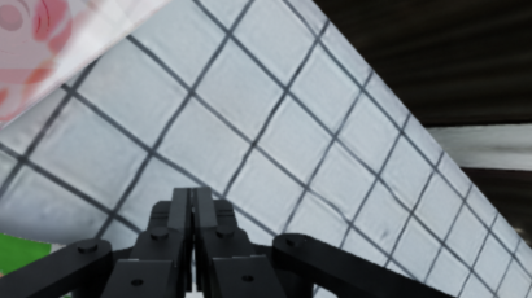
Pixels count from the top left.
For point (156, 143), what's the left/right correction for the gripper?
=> Left by 1.8 cm
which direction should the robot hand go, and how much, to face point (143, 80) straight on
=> Left by 2.3 cm, up by 4.0 cm
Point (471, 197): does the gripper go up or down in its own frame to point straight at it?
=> Down
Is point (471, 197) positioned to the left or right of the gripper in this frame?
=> Right
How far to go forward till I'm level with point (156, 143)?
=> Approximately 7.2 cm
